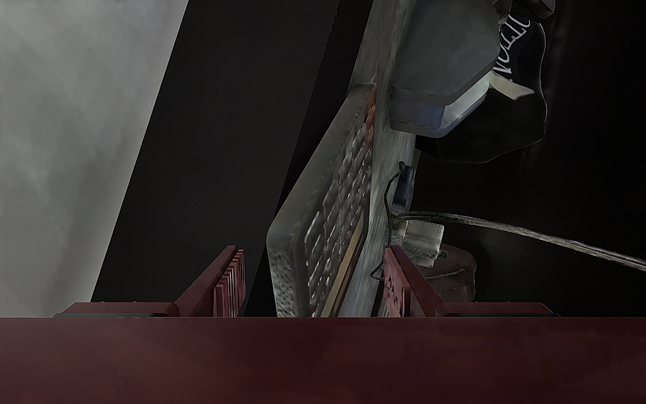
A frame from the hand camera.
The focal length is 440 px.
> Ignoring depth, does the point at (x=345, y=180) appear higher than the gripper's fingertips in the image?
Yes.
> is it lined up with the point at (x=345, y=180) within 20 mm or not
no
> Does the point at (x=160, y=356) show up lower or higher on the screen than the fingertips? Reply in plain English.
The point at (x=160, y=356) is lower in the picture.
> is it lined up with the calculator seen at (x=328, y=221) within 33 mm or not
yes
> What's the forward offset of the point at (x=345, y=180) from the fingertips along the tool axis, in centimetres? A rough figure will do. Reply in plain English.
Moving straight along its axis, the tool tip reaches the level of the point at (x=345, y=180) after 4 cm.
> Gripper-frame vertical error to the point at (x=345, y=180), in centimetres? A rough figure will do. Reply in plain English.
The up/down offset of the point at (x=345, y=180) from the tool axis, in the gripper's own frame, is 3 cm up.
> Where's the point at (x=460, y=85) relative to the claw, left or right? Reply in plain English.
To bring the tool in line with the point at (x=460, y=85), nudge it right.
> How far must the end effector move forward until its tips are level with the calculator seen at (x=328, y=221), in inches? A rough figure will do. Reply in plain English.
For the fingertips to be even with the calculator seen at (x=328, y=221), the arm must advance 1 in.
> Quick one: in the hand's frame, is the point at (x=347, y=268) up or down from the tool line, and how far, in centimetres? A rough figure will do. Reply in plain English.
For the arm to point straight at the point at (x=347, y=268), its up/down shift in gripper coordinates is 3 cm down.
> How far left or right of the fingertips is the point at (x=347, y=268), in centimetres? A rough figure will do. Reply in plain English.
I need to move sideways to line up with the point at (x=347, y=268), and the move is 2 cm to the right.
